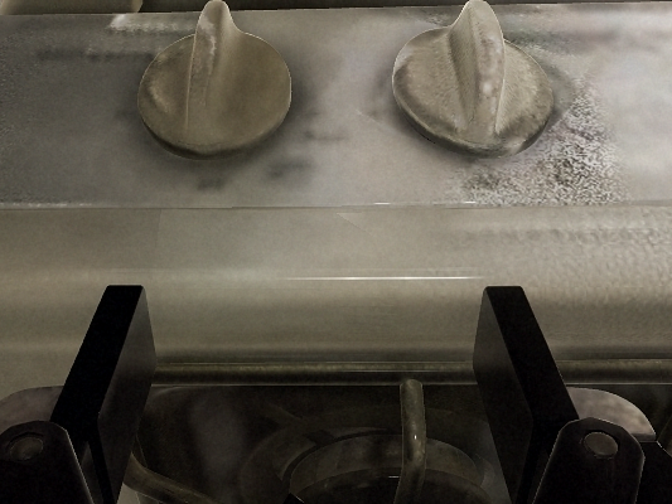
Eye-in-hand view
Q1. What's the camera depth reading for the surface at (309, 486)? Give it in cm. Number only.
A1. 30

Q2. Give the 3D distance separating the surface at (218, 490) and the surface at (565, 427). Give it in cm. Number only.
A2. 26

Q3. Less than 40 centimetres from the camera: is that where the surface at (327, 483) is? (yes/no)
A3. yes

Q4. Do you think the burner knob at pixel (206, 110) or the surface at (576, 410) is closer to the camera?
A4. surface at (576, 410)

Q5. What is the true 3D distance from the burner knob at pixel (206, 110) to the burner grate at pixel (434, 374)? Give it in cm. Number only.
A5. 12

Q6. Is the surface at (565, 427) farther from the camera than the burner grate at pixel (434, 374), or is it the other way around?
A6. burner grate at pixel (434, 374)

Q7. How big is the depth gap between the surface at (218, 490) and the surface at (648, 402)? Give it in cm. Number only.
A7. 6

